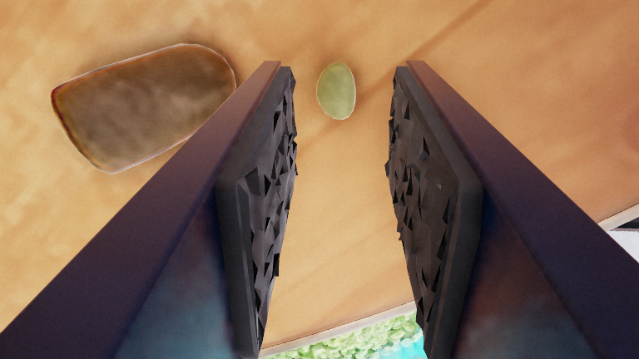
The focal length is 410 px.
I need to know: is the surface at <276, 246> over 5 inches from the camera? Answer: no
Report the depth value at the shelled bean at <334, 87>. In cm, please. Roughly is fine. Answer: around 10 centimeters
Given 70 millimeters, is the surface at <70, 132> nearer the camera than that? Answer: no
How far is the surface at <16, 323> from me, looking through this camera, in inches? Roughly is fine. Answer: around 1 inch
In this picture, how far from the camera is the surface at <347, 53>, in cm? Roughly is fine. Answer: around 10 centimeters
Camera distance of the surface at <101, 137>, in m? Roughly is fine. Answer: around 0.09 meters
